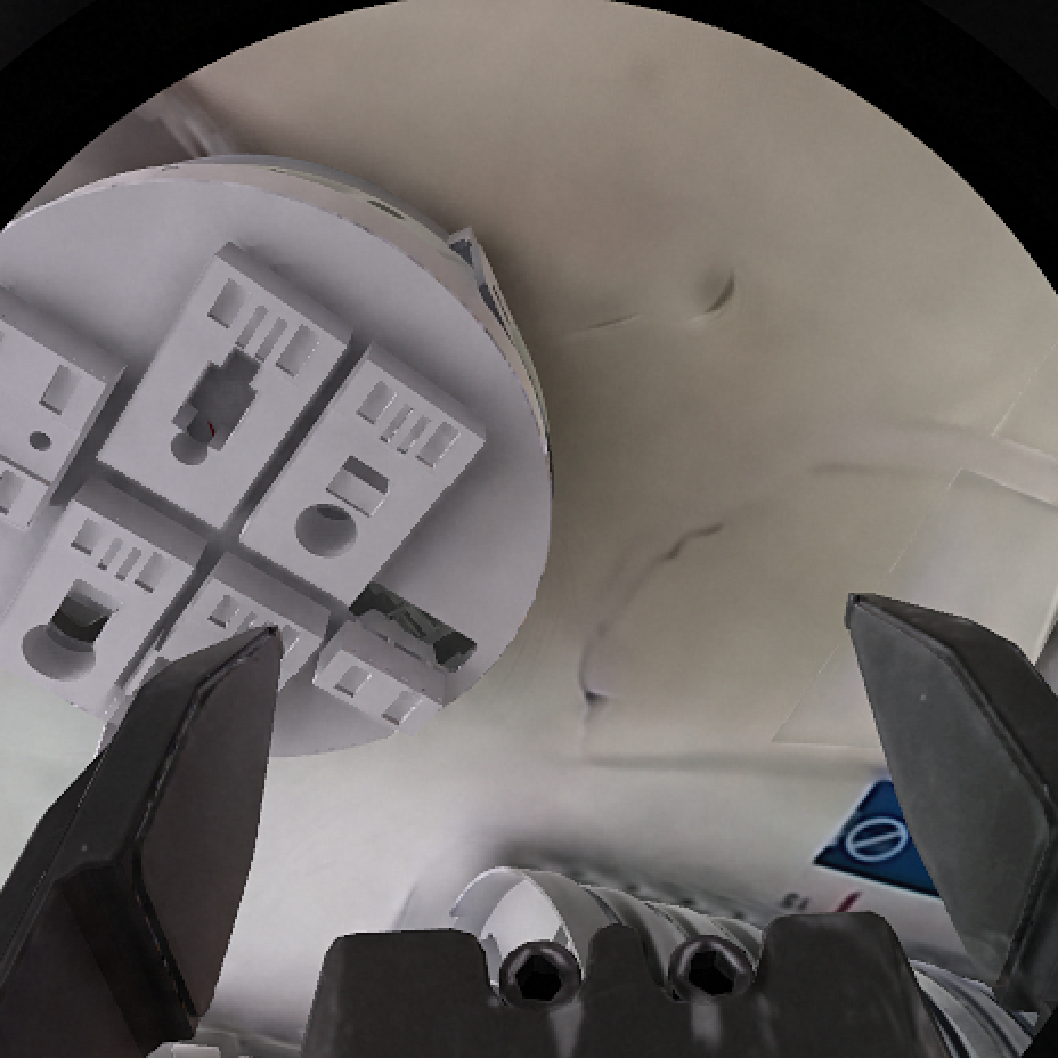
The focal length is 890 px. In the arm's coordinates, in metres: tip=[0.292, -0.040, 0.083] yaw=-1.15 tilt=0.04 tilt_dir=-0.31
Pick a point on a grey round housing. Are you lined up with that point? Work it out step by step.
Grey round housing: at (69, 375)
Where the gripper would land: (546, 521)
Gap right in the picture ≈ -0.068 m
Gap up in the picture ≈ 0.039 m
Picture right, in the arm's axes = (cos(yaw), sin(yaw)) = (cos(-1.15), sin(-1.15)) = (0.408, -0.913)
Picture up, in the arm's axes = (-sin(yaw), cos(yaw)) = (0.913, 0.408)
Move = gap right · picture right + gap up · picture up = -0.068 · (0.408, -0.913) + 0.039 · (0.913, 0.408) = (0.008, 0.078) m
Target = tip + move = (0.292, -0.040) + (0.008, 0.078) = (0.300, 0.038) m
Length of the move = √(0.008² + 0.078²) = 0.078 m
Lined up (within 0.02 m)? 0.078 ≥ 0.02, so no
